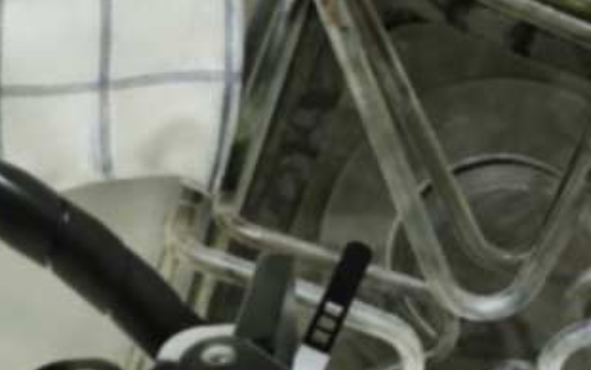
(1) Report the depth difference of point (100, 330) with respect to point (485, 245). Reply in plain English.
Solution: The offset in depth of point (100, 330) relative to point (485, 245) is 2.2 inches.
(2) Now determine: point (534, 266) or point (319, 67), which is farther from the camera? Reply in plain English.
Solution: Depth comparison of point (534, 266) and point (319, 67): the farther is point (319, 67).
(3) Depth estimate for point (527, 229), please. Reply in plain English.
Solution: The distance from the camera to point (527, 229) is 10.8 inches.
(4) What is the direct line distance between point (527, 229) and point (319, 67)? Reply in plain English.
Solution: The distance from point (527, 229) to point (319, 67) is 3.9 inches.
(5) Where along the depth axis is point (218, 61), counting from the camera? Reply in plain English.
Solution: From where the picture was taken, point (218, 61) is about 8.7 inches away.
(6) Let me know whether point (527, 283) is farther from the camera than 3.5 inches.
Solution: yes
